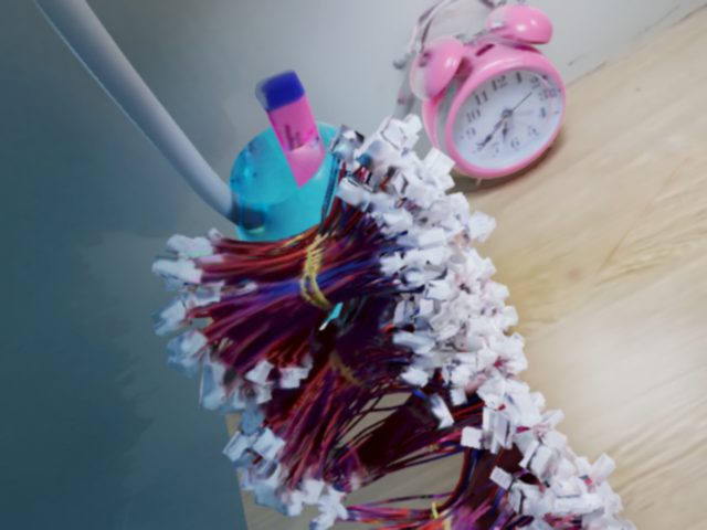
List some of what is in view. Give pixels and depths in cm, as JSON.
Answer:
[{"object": "pink alarm clock", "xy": [502, 75], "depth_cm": 30.1}]

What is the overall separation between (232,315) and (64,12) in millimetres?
121

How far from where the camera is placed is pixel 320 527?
0.717 feet

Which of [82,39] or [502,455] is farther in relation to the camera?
[502,455]

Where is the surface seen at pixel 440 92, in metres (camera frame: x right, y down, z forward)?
(0.054, -0.107, 0.310)

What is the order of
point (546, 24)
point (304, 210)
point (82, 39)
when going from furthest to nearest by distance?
1. point (546, 24)
2. point (304, 210)
3. point (82, 39)

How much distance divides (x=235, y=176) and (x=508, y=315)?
0.173 metres

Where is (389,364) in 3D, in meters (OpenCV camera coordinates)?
(0.017, 0.046, 0.232)

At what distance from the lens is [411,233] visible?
19.3 cm

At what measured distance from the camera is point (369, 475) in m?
0.238

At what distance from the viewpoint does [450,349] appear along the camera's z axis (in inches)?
8.30

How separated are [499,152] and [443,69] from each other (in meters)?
0.076

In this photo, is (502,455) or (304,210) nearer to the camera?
(502,455)

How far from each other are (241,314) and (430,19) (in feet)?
0.670

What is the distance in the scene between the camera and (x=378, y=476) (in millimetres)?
244

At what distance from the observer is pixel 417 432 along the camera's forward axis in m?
0.244

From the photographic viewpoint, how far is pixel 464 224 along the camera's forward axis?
0.676ft

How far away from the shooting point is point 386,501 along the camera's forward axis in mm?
225
